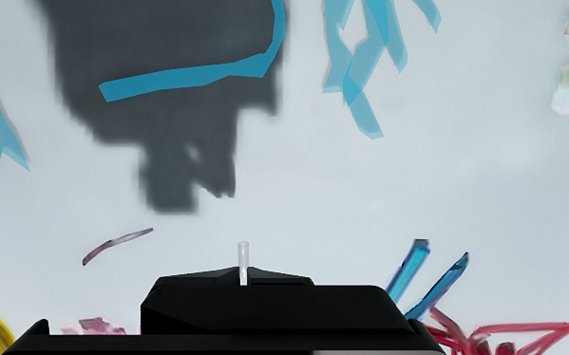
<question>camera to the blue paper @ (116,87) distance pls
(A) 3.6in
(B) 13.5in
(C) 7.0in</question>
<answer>C</answer>
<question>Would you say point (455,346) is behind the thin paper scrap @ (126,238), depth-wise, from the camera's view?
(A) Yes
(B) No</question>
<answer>A</answer>
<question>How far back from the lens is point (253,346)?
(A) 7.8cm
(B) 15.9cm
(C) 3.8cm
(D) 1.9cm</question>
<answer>A</answer>
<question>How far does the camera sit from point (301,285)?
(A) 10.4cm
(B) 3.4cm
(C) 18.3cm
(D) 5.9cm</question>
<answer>A</answer>
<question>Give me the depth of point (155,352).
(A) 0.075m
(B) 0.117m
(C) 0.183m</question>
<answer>A</answer>
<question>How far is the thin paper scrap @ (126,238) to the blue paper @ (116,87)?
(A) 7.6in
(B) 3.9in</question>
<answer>B</answer>
